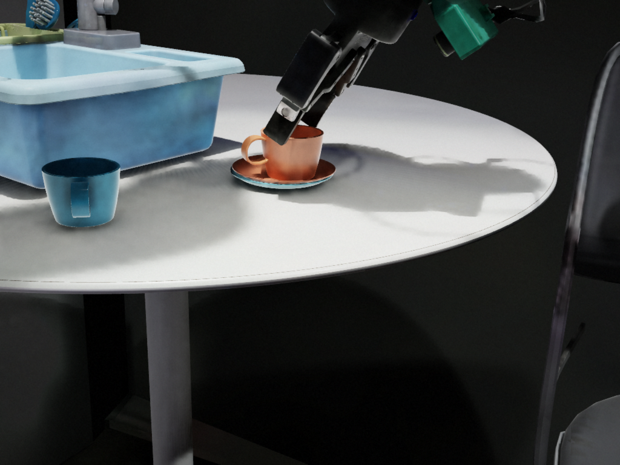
- depth to the light blue toy sink at pixel (112, 59): 0.81 m
- the blue utensil at pixel (49, 13) camera depth: 0.93 m
- excess range of the point at (447, 389) relative to the point at (155, 345): 0.73 m
- Euclidean the point at (361, 444)–the light blue toy sink at pixel (112, 59): 1.33 m
- depth reading for the point at (295, 309): 1.88 m
